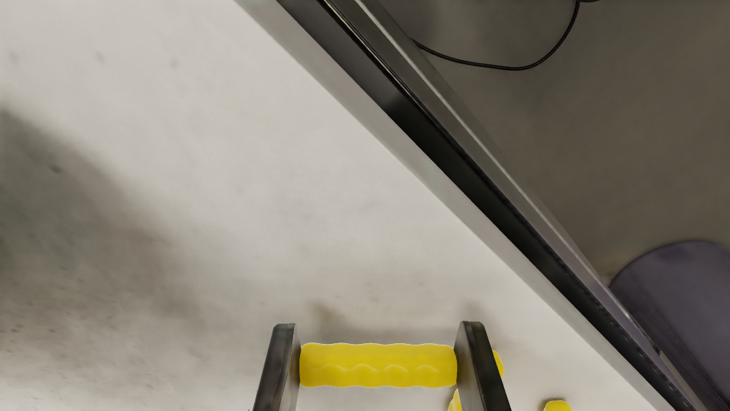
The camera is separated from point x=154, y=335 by 14.8 cm.
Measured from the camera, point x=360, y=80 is 14.9 cm away.
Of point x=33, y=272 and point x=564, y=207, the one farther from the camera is point x=564, y=207.
